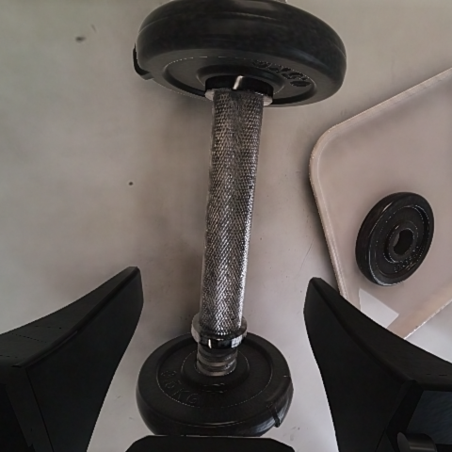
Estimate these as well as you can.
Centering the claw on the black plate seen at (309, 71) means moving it 3.2 cm right and 9.1 cm up.
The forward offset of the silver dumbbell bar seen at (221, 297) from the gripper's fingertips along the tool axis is 1.2 cm.
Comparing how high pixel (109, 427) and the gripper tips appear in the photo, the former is lower.
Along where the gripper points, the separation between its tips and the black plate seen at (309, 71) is 0.9 cm.
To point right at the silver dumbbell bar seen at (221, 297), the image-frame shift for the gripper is down.
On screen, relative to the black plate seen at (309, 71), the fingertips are lower.
